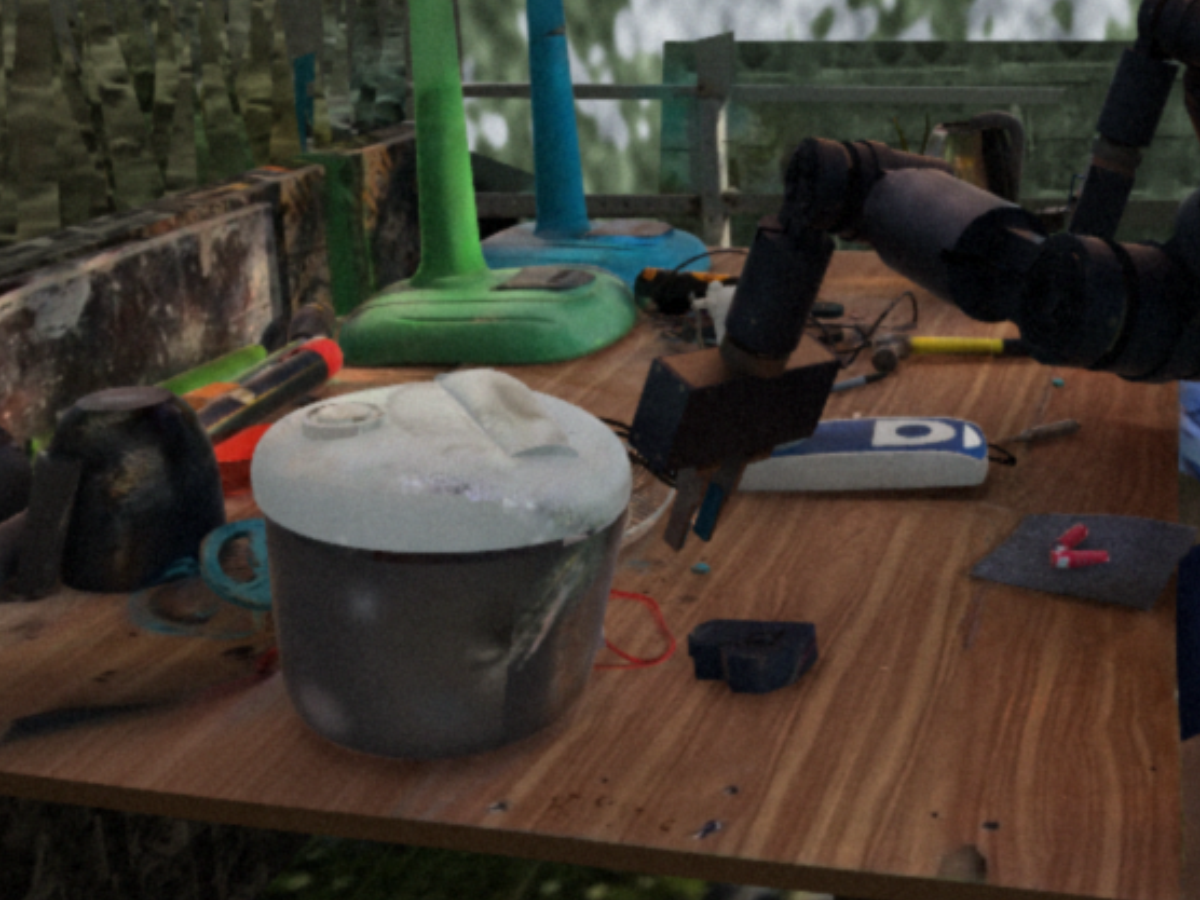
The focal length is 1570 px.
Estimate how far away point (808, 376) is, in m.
1.183
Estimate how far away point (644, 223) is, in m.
2.264
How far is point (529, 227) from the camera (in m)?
2.299
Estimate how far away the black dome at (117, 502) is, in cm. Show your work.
Actual size ≈ 16.7 cm
Endpoints: (115, 388), (120, 593)
Size in the image = √((120 - 115)² + (593 - 388)²) = 205 px
Distance from the camera = focal length · actual size / size in the image = 1570 · 16.7 / 205 = 127.9 cm
